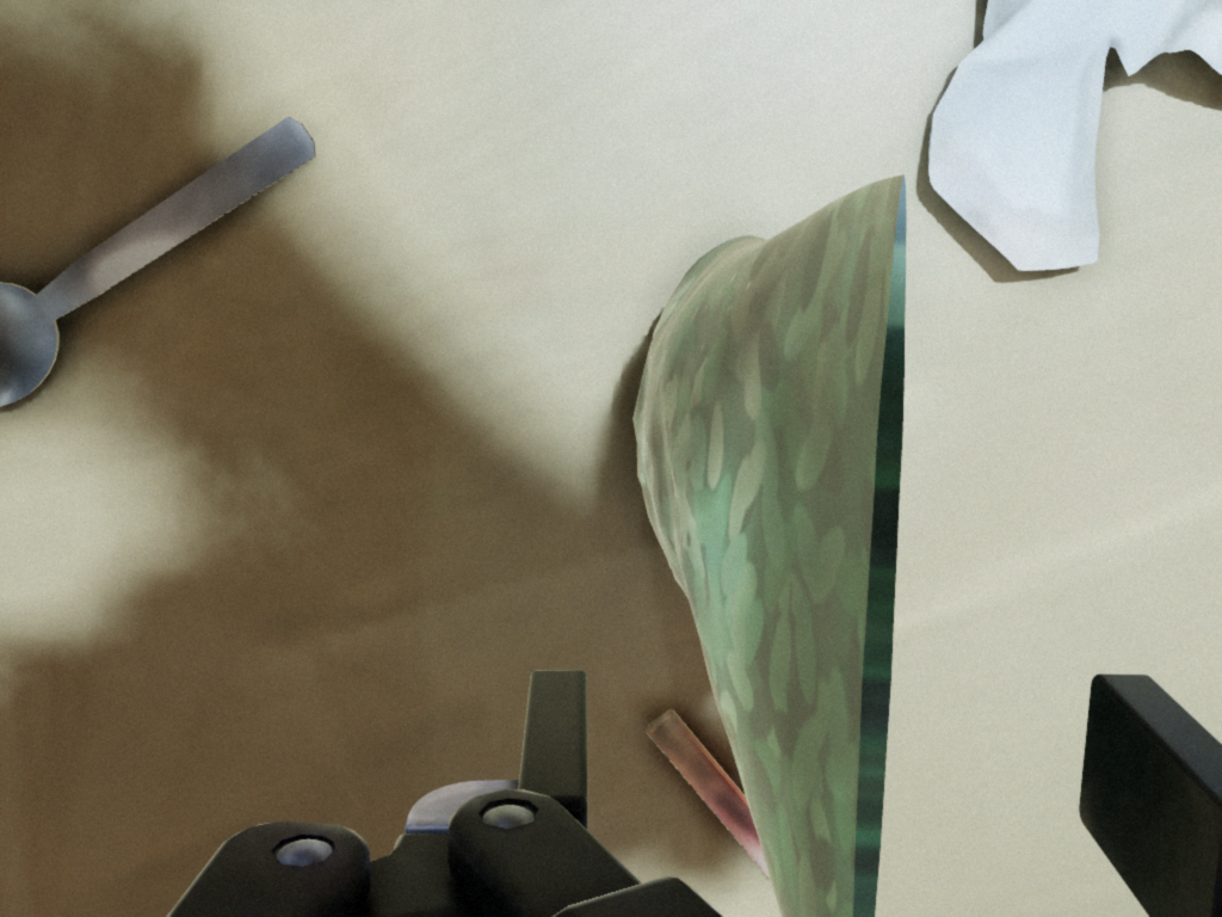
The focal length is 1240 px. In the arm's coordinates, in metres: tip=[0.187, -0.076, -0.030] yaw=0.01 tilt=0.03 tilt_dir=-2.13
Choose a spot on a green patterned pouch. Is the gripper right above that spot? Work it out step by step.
Green patterned pouch: at (776, 602)
Where the gripper would land: (786, 610)
Offset right in the picture ≈ -0.001 m
Offset up in the picture ≈ -0.001 m
Picture right, in the arm's axes = (cos(yaw), sin(yaw)) = (cos(0.01), sin(0.01)) = (1.000, 0.010)
Picture up, in the arm's axes = (-sin(yaw), cos(yaw)) = (-0.010, 1.000)
Move = offset right × picture right + offset up × picture up = -0.001 × (1.000, 0.010) + (-0.001) × (-0.010, 1.000) = (-0.001, -0.001) m
Target = tip + move = (0.187, -0.076) + (-0.001, -0.001) = (0.186, -0.077) m
Length of the move = √((-0.001)² + (-0.001)²) = 0.001 m
Lined up (within 0.02 m)? 0.001 < 0.02, so yes
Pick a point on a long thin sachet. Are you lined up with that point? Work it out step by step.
Long thin sachet: at (732, 812)
Where the gripper would land: (786, 610)
Offset right in the picture ≈ 0.008 m (as if seen from straight overhead; perspective puts the point's pixel left of the landing spot)
Offset up in the picture ≈ -0.127 m
Picture right, in the arm's axes = (cos(yaw), sin(yaw)) = (cos(0.01), sin(0.01)) = (1.000, 0.010)
Picture up, in the arm's axes = (-sin(yaw), cos(yaw)) = (-0.010, 1.000)
Move = offset right × picture right + offset up × picture up = 0.008 × (1.000, 0.010) + (-0.127) × (-0.010, 1.000) = (0.009, -0.127) m
Target = tip + move = (0.187, -0.076) + (0.009, -0.127) = (0.196, -0.203) m
Length of the move = √(0.009² + (-0.127)²) = 0.127 m
Lined up (within 0.02 m)? 0.127 ≥ 0.02, so no
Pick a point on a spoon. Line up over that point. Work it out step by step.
Spoon: at (266, 165)
Where the gripper would land: (786, 610)
Offset right in the picture ≈ -0.130 m
Offset up in the picture ≈ 0.073 m
Picture right, in the arm's axes = (cos(yaw), sin(yaw)) = (cos(0.01), sin(0.01)) = (1.000, 0.010)
Picture up, in the arm's axes = (-sin(yaw), cos(yaw)) = (-0.010, 1.000)
Move = offset right × picture right + offset up × picture up = -0.130 × (1.000, 0.010) + 0.073 × (-0.010, 1.000) = (-0.131, 0.072) m
Target = tip + move = (0.187, -0.076) + (-0.131, 0.072) = (0.056, -0.004) m
Length of the move = √((-0.131)² + 0.072²) = 0.149 m
Already lined up (within 0.02 m)? 0.149 ≥ 0.02, so no
